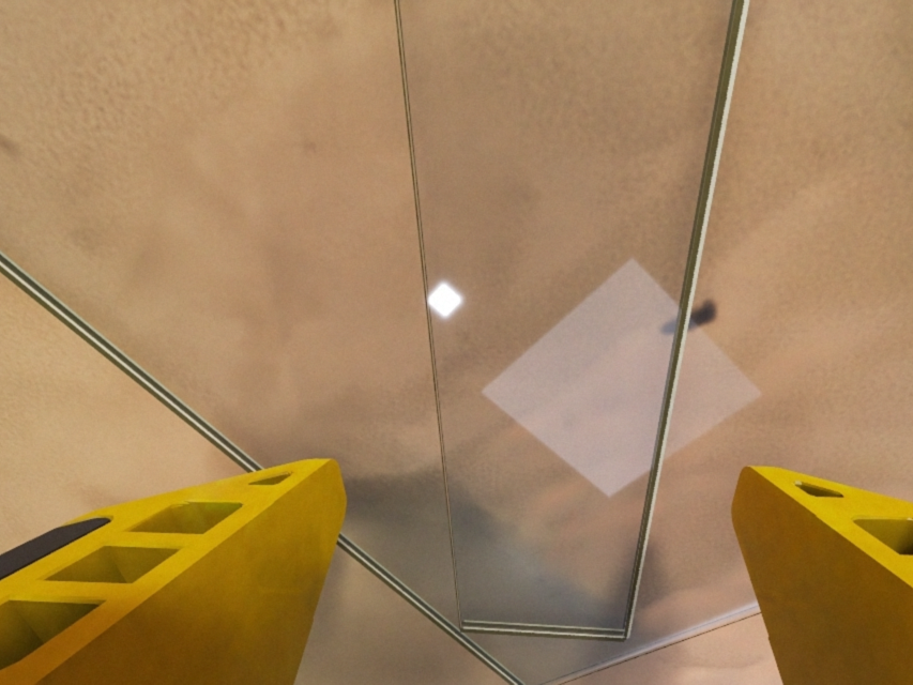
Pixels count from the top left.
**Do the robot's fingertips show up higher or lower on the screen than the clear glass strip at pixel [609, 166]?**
Lower

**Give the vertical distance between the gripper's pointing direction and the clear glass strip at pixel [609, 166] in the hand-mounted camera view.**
5.7 cm up

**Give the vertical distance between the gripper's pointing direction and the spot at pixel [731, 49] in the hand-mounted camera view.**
7.5 cm up

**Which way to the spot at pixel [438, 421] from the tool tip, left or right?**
Left

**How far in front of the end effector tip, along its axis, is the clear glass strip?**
1.9 cm

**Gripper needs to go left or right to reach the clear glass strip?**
Right

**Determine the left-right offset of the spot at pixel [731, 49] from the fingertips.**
2.9 cm to the right

